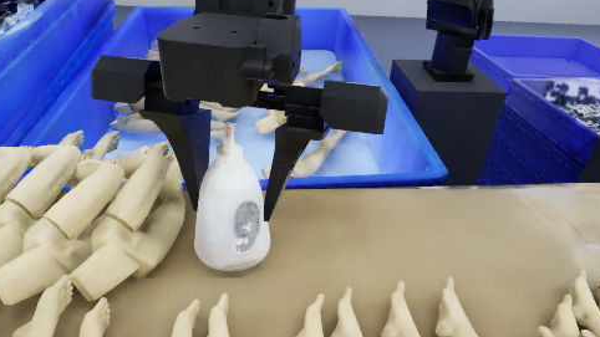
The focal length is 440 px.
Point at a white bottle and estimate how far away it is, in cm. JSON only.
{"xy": [227, 244], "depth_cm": 29.1}
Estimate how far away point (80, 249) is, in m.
0.291
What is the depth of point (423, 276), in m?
0.326
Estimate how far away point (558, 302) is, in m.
0.313
